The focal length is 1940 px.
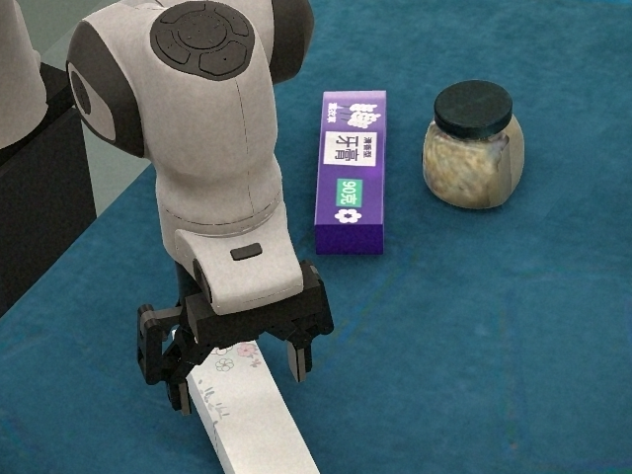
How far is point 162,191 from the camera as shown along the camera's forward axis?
1329 millimetres

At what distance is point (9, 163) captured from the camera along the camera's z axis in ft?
5.887

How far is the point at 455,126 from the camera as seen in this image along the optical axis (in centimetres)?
165.9

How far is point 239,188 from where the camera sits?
51.38 inches

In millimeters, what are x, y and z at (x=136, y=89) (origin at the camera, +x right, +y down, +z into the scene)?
(-120, -99, 1298)

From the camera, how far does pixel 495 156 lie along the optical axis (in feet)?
5.477

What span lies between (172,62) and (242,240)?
0.143 m

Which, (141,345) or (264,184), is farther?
(141,345)

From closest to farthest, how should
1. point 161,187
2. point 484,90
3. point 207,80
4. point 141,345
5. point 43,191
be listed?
point 207,80
point 161,187
point 141,345
point 484,90
point 43,191

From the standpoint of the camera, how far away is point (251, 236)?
1.325 metres

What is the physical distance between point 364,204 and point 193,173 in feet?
1.313

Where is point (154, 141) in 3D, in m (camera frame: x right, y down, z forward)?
(-0.108, -0.064, 1.295)

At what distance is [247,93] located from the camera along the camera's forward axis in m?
1.260

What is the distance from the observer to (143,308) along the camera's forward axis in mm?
1410

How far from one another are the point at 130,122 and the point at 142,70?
4.9 cm

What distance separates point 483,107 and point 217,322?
44.3 cm

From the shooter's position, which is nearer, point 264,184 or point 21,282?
point 264,184
